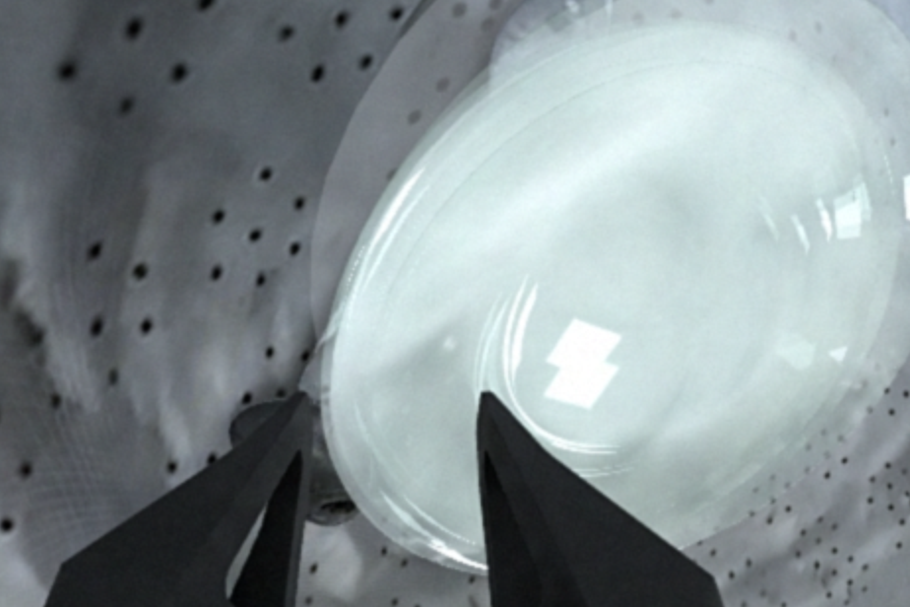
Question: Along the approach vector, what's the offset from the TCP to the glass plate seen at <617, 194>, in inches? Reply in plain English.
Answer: Moving straight along its axis, the tool tip reaches the level of the glass plate seen at <617, 194> after 0.8 in.

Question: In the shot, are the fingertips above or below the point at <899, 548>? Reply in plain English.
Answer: In the shot, the fingertips are above the point at <899, 548>.

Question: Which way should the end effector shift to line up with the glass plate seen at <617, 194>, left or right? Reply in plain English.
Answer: To center on the glass plate seen at <617, 194>, the arm must translate right.

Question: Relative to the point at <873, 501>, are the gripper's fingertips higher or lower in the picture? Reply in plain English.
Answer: In the picture, the gripper's fingertips appear higher than the point at <873, 501>.

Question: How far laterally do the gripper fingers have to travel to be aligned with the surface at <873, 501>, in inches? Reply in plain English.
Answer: Laterally, the surface at <873, 501> lies away from the gripper tips by 11.9 in right.

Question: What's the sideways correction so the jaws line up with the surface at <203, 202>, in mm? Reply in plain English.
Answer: The arm's lateral step to align the jaws with the surface at <203, 202> is 41 mm left.

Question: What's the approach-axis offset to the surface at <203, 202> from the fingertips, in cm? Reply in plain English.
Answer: Counting only the direction the gripper points, the surface at <203, 202> is ahead of the jaw tips by 0.7 cm.

